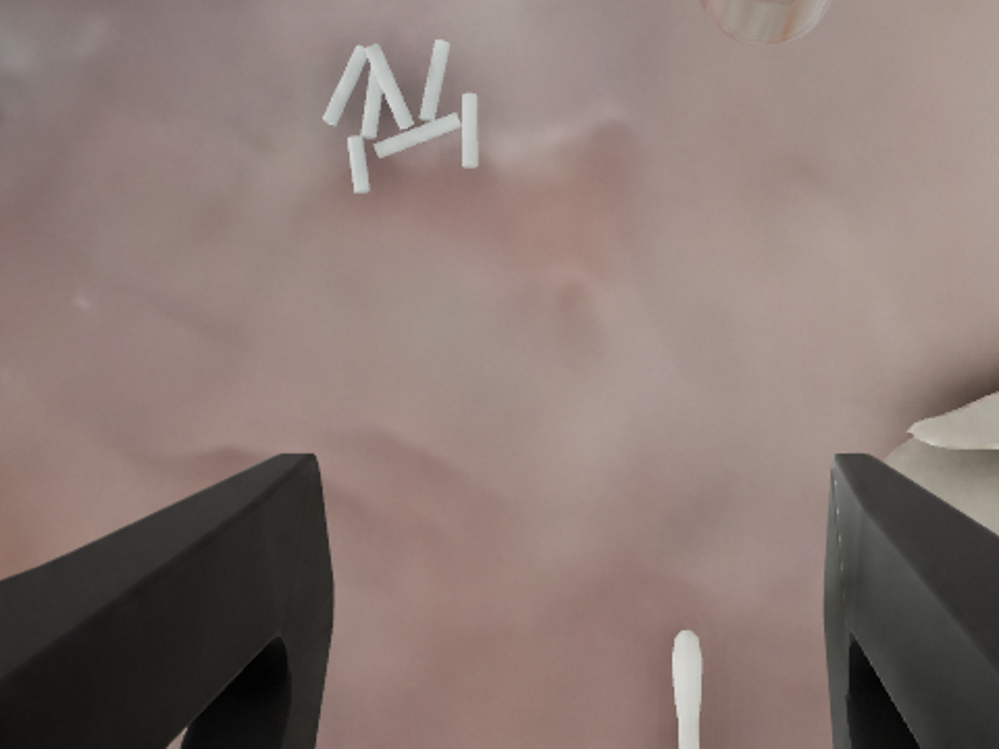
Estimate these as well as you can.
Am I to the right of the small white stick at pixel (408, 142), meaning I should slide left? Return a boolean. True
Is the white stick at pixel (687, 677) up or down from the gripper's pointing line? down
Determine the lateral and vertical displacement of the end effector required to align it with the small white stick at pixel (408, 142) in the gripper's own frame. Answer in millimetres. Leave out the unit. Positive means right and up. [-30, -17]
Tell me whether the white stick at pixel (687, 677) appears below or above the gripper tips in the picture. Below
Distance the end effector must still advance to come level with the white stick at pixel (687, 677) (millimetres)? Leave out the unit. 79
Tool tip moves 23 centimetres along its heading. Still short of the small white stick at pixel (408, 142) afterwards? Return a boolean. False
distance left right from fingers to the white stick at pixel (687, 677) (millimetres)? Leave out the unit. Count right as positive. +10
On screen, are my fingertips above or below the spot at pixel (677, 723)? Above
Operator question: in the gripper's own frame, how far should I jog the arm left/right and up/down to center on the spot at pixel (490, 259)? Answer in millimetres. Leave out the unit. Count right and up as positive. [-19, -32]
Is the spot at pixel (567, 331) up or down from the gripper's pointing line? down
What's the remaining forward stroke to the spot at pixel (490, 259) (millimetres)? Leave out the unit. 115
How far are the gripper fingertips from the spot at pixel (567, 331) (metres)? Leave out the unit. 0.117
